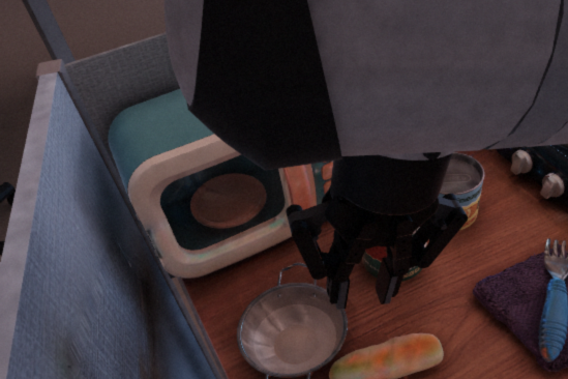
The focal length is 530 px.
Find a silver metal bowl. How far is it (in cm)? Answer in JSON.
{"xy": [276, 341], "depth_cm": 49.5}
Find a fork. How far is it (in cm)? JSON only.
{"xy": [558, 298], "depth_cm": 46.5}
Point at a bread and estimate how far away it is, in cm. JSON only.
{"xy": [423, 349], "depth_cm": 45.0}
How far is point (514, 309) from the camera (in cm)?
48.0
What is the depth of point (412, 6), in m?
0.146
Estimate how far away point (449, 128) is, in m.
0.178
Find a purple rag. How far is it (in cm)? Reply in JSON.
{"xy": [508, 301], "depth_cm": 48.5}
